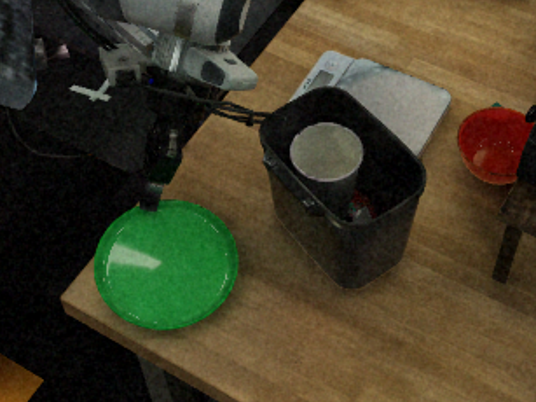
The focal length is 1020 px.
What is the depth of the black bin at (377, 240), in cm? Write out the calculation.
Actual size ≈ 23.0 cm
Edge pixels: (279, 108), (404, 254)
Size in pixels = √((404 - 279)² + (254 - 108)²) = 192 px
Distance from the camera = focal length · actual size / size in pixels = 1020 · 23.0 / 192 = 122.2 cm
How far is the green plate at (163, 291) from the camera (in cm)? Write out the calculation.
Actual size ≈ 17.6 cm
Edge pixels: (94, 264), (239, 264)
Size in pixels = 239 - 94 = 145 px
Distance from the camera = focal length · actual size / size in pixels = 1020 · 17.6 / 145 = 123.8 cm
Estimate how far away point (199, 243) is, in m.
1.26
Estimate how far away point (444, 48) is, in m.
1.48
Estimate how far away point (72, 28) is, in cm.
151.0
